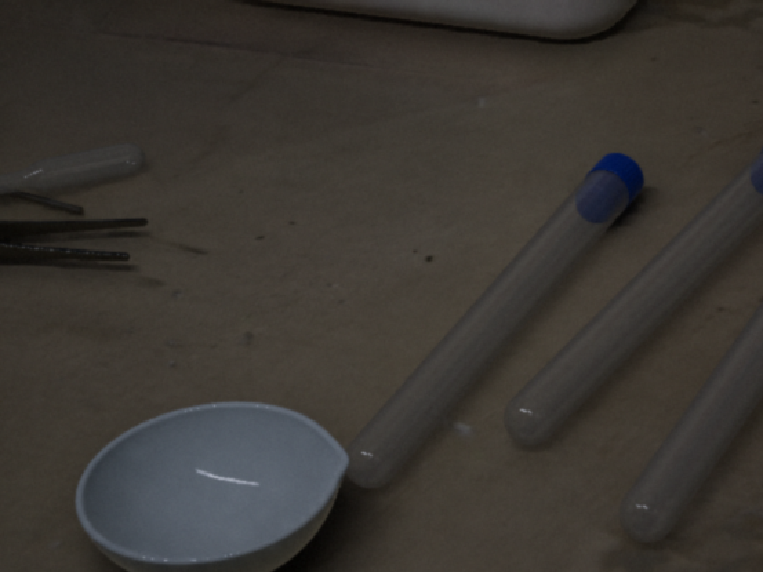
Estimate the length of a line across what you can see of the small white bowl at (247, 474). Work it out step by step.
Actual span: about 6.6 cm
Opposite edges: (81, 525), (349, 466)
Span in pixels = sqrt((349 - 81)^2 + (525 - 466)^2) = 274 px
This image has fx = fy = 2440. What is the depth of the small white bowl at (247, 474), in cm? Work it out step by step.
Depth = focal length * actual span / span in pixels = 2440 * 6.6 / 274 = 58.8 cm
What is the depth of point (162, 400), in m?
0.671
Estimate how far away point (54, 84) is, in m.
0.841
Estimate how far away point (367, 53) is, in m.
0.841
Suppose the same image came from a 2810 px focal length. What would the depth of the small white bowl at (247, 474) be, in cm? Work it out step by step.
Depth = focal length * actual span / span in pixels = 2810 * 6.6 / 274 = 67.7 cm
